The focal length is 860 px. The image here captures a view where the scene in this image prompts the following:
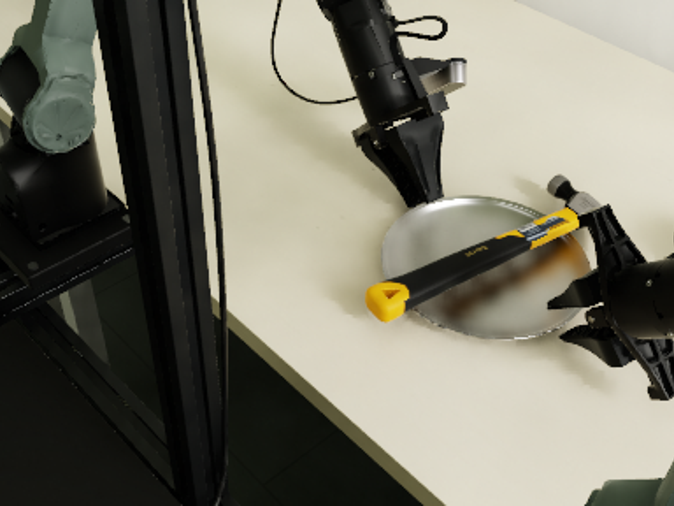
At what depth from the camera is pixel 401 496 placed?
1497mm

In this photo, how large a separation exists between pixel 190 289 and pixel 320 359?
0.260 metres

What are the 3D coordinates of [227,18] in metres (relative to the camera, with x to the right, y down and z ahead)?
(-0.153, -0.327, 1.193)

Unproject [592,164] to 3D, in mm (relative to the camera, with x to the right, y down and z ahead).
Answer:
(287, -100, 968)

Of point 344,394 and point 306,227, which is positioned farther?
point 306,227

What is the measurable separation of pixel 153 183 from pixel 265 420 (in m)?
1.226

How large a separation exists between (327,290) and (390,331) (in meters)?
0.075

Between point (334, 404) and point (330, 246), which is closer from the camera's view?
point (334, 404)

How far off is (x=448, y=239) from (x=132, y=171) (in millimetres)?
473

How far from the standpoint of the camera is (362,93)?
0.850 metres

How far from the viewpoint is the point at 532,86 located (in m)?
1.086

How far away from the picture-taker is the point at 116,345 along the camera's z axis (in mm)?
1728

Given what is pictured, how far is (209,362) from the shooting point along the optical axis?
54.8 cm

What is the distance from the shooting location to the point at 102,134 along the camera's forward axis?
979 mm

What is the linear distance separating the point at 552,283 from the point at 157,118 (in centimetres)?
51.2

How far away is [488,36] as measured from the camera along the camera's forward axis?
118.0 cm

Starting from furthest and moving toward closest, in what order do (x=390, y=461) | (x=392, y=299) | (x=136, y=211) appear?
(x=392, y=299)
(x=390, y=461)
(x=136, y=211)

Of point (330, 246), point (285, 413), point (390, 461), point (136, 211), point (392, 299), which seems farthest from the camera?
point (285, 413)

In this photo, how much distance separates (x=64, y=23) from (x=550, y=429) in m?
0.516

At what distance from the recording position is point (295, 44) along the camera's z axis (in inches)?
45.09

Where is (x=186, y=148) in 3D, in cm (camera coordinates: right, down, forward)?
(-7.6, -5.3, 43.5)

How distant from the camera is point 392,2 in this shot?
1.245 m
